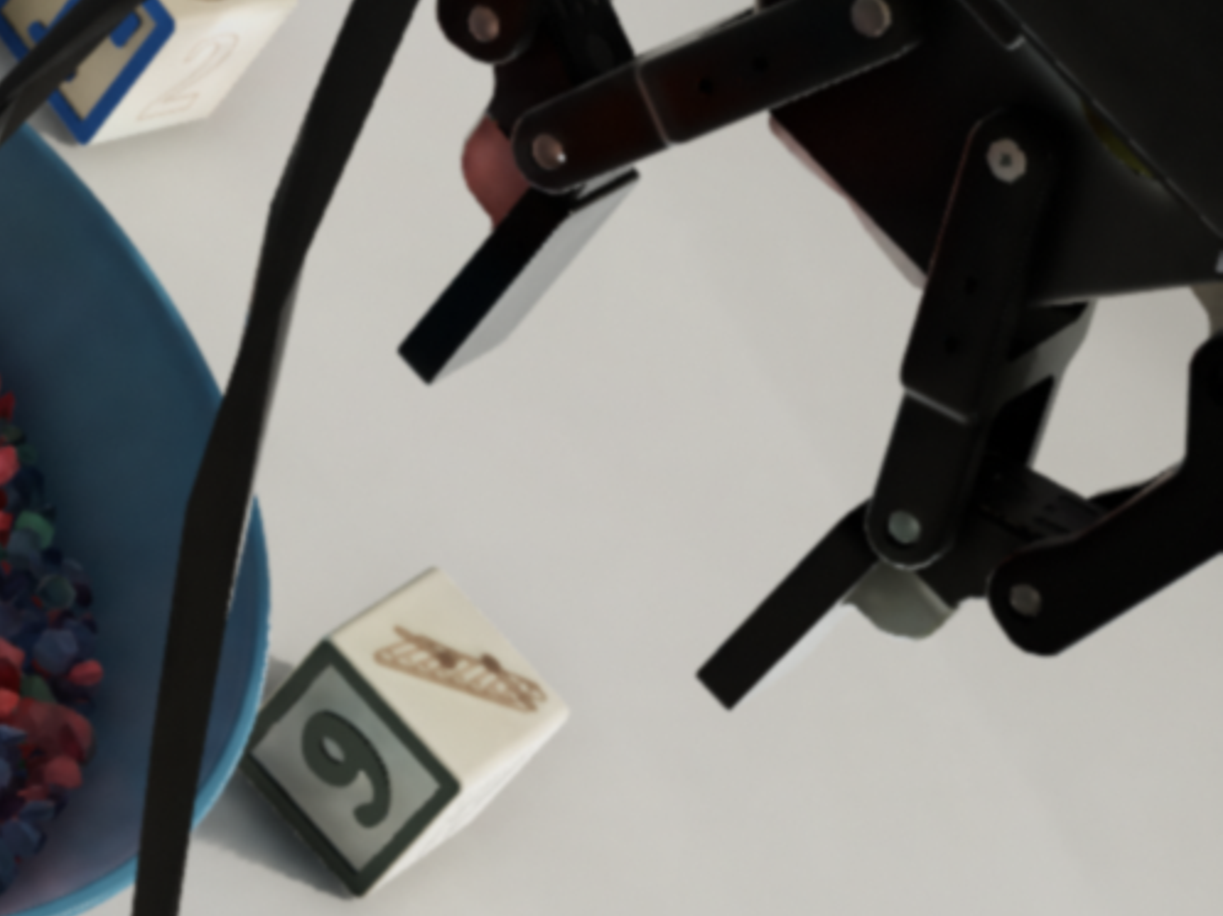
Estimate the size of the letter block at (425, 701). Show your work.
Real span ≈ 4.2 cm
Edge pixels: (289, 827), (500, 633)
Span in pixels = √((500 − 289)² + (827 − 633)²) = 287 px
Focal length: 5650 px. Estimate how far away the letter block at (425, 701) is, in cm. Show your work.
Distance from the camera = focal length × real span ÷ span in pixels = 5650 × 4.2 ÷ 287 = 82.7 cm
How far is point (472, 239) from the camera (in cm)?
93.5
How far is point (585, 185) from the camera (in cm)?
76.5
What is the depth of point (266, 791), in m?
0.818
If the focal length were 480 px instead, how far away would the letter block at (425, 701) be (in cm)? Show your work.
Distance from the camera = focal length × real span ÷ span in pixels = 480 × 4.2 ÷ 287 = 7.0 cm
